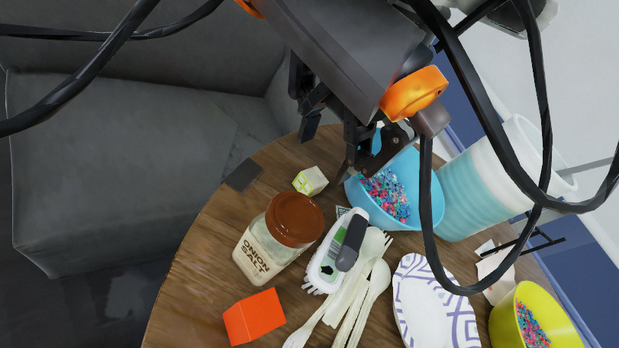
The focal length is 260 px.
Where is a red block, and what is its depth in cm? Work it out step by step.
Pixel: (242, 329)
Edge pixels: (245, 298), (260, 336)
Apparent size = sqrt((260 - 245)^2 + (336 - 298)^2) = 41 px
Real size: about 2.9 cm
Depth = focal length * real size / apparent size = 260 * 2.9 / 41 = 18.4 cm
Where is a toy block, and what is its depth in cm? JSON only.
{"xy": [309, 176], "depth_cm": 32.5}
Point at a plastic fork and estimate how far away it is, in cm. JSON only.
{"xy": [301, 339], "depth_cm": 23.6}
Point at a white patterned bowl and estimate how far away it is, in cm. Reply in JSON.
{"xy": [423, 314], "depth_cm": 34.9}
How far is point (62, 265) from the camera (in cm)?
81.4
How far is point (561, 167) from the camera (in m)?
0.391
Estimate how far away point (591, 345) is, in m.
0.926
